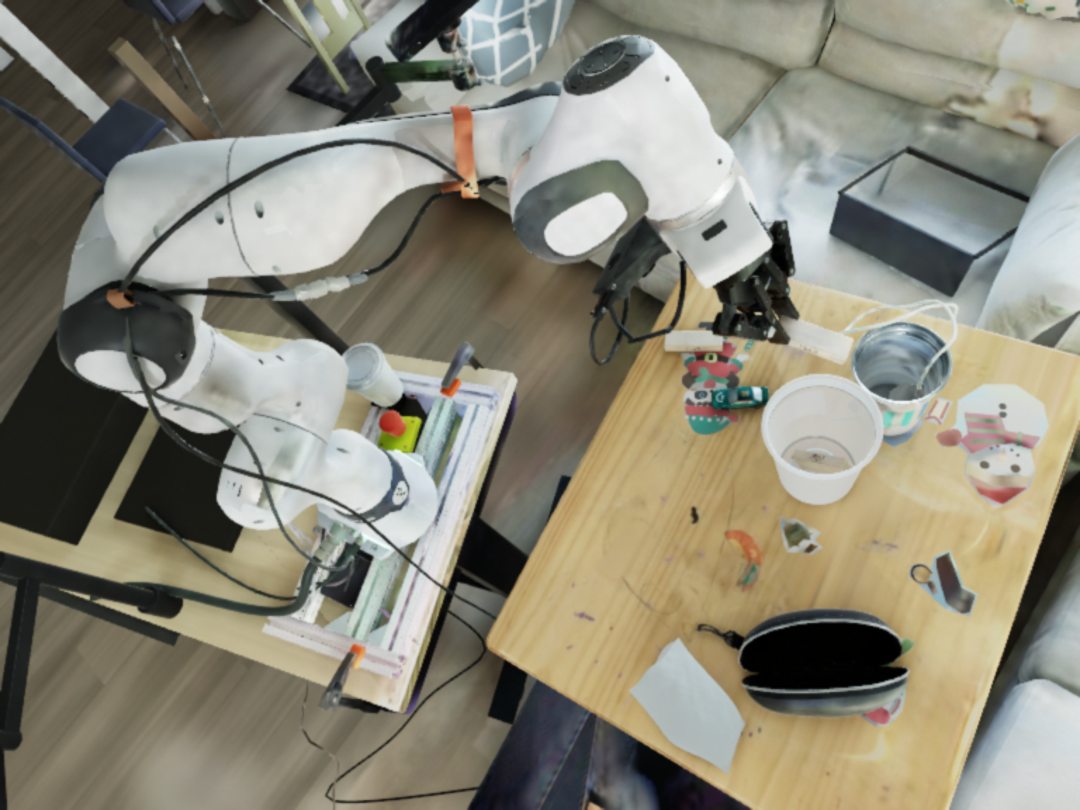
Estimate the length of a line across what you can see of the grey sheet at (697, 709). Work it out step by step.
Actual size ≈ 7.9 cm
Edges: (666, 736), (722, 689)
Size in pixels = √((722 - 666)² + (736 - 689)²) = 73 px
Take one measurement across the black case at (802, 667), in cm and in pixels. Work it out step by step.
Actual size ≈ 10.2 cm
Edges: (802, 610), (802, 716)
Size in pixels = 716 - 610 = 106 px
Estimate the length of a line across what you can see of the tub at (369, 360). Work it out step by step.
Actual size ≈ 12.8 cm
Edges: (350, 347), (386, 406)
Size in pixels = √((386 - 350)² + (406 - 347)²) = 69 px
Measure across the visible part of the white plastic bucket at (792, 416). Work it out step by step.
Actual size ≈ 14.2 cm
Edges: (781, 483), (854, 382)
Size in pixels = √((854 - 781)² + (483 - 382)²) = 125 px
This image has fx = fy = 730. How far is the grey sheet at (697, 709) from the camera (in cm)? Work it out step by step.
Distance = focal length · actual size / size in pixels = 730 · 7.9 / 73 = 79.0 cm
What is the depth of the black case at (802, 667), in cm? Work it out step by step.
Distance = focal length · actual size / size in pixels = 730 · 10.2 / 106 = 70.2 cm
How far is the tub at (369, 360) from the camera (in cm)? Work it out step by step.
Distance = focal length · actual size / size in pixels = 730 · 12.8 / 69 = 135.4 cm
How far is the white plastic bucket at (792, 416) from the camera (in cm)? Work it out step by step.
Distance = focal length · actual size / size in pixels = 730 · 14.2 / 125 = 82.9 cm
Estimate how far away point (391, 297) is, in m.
2.45
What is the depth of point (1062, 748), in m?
1.09
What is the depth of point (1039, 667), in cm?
115.9
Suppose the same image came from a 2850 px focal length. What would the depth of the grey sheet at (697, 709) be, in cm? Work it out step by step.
Distance = focal length · actual size / size in pixels = 2850 · 7.9 / 73 = 308.4 cm
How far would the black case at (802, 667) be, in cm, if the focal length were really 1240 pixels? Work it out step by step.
Distance = focal length · actual size / size in pixels = 1240 · 10.2 / 106 = 119.3 cm
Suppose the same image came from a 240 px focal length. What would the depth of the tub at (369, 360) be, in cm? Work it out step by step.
Distance = focal length · actual size / size in pixels = 240 · 12.8 / 69 = 44.5 cm
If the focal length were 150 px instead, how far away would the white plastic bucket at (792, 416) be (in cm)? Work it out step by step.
Distance = focal length · actual size / size in pixels = 150 · 14.2 / 125 = 17.0 cm
